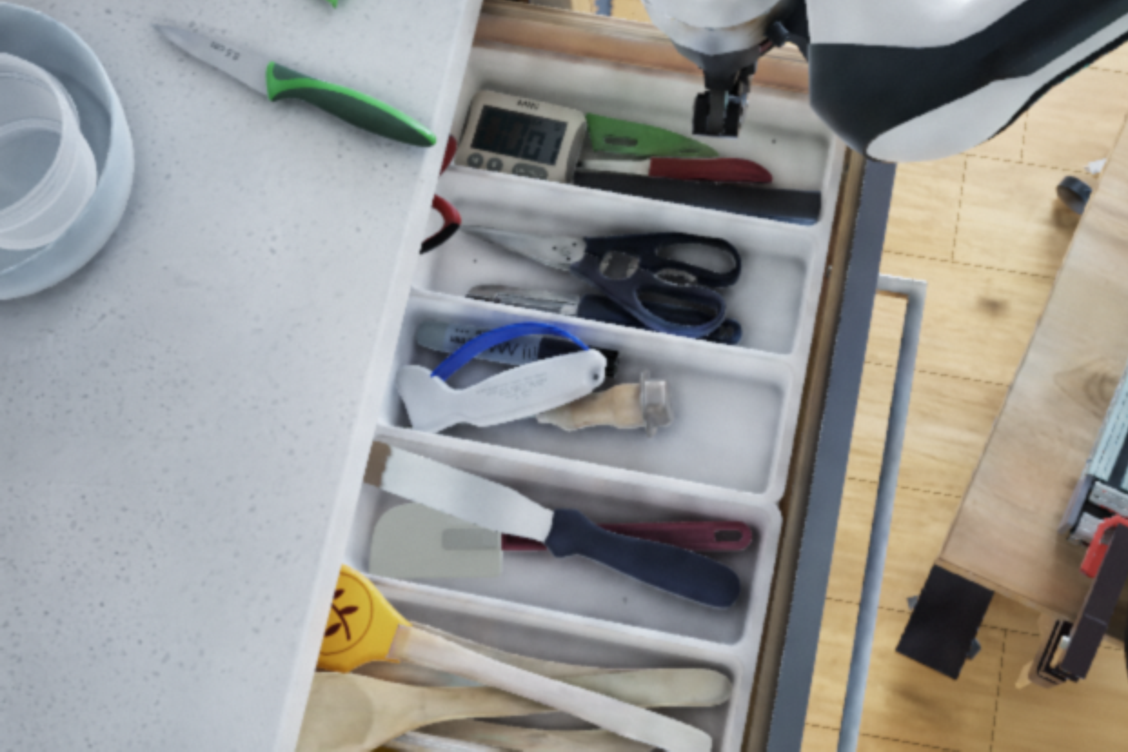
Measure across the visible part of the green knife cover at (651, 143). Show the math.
Actual size ≈ 9.4 cm
Edges: (588, 131), (717, 157)
Apparent size = √((717 − 588)² + (157 − 131)²) = 132 px
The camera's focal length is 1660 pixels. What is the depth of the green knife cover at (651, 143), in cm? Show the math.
Depth = focal length × actual size ÷ apparent size = 1660 × 9.4 ÷ 132 = 118.2 cm
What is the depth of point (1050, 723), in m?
1.785
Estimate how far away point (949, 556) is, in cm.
113.6
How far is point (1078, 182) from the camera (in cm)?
191.9
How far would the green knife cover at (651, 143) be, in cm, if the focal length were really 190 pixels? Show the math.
Depth = focal length × actual size ÷ apparent size = 190 × 9.4 ÷ 132 = 13.5 cm
